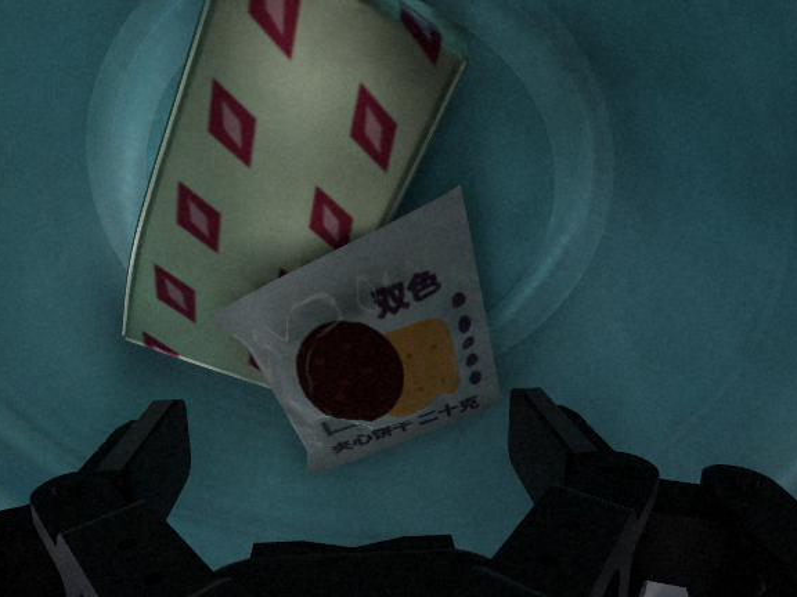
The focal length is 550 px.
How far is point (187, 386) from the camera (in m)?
0.22
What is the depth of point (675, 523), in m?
0.10
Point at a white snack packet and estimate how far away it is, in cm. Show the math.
Pixel: (389, 355)
Endpoints: (276, 398), (481, 293)
Apparent span = sqrt((481 - 276)^2 + (398 - 293)^2) = 230 px
True span ≈ 7.9 cm
Depth = focal length * true span / apparent span = 550 * 7.9 / 230 = 18.9 cm
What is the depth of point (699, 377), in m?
0.15
